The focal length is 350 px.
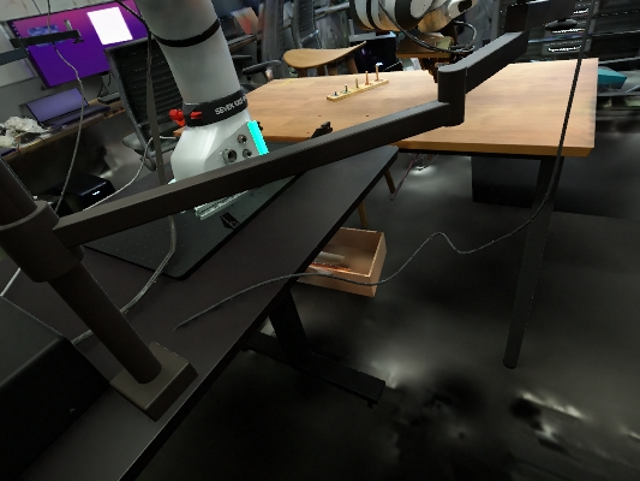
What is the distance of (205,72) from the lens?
618 millimetres

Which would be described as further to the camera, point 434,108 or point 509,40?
point 509,40

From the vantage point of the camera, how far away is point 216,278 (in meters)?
0.536

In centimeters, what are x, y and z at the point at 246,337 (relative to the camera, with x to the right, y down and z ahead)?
(-9.2, 12.2, 44.7)

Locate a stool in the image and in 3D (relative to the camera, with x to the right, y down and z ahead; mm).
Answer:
(299, 61), at (-96, -835, 1661)

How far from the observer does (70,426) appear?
1.248 ft

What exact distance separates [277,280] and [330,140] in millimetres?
258

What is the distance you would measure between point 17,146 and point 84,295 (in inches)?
78.00

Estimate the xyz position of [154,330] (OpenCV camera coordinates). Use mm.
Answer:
(-221, 119, 475)

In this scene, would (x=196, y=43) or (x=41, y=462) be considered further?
(x=196, y=43)

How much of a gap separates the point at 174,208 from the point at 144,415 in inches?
9.30

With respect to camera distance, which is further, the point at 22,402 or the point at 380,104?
the point at 380,104

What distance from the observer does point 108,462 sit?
1.126ft

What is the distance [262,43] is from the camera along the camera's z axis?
251.4 cm

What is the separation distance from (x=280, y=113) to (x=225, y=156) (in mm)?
574

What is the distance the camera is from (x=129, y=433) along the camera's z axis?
36.3 centimetres

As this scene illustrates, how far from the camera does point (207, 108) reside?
645mm

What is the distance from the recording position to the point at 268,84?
1552 millimetres

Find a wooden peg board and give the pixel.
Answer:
(351, 91)
